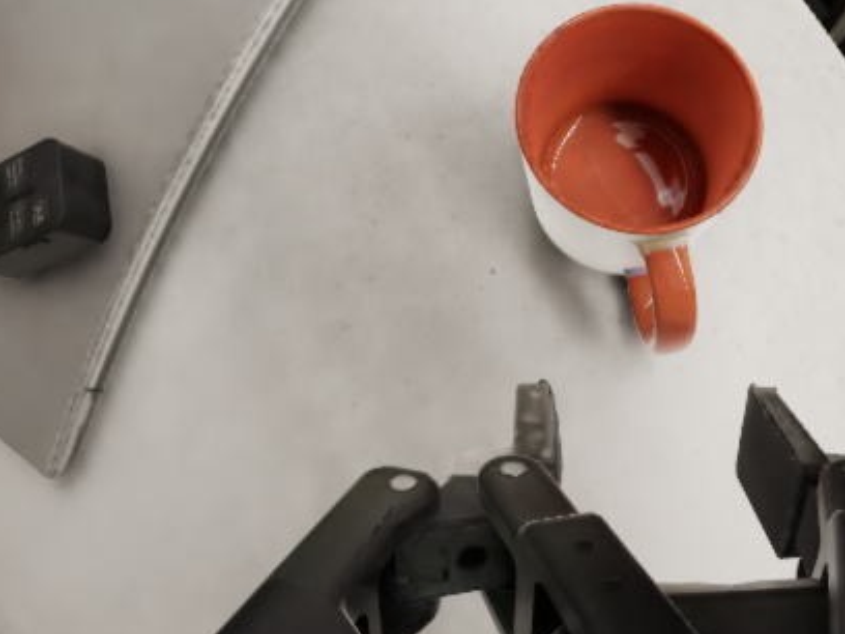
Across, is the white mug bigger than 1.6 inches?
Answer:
yes
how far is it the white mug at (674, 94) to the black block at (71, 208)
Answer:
The white mug at (674, 94) and the black block at (71, 208) are 10.7 inches apart.
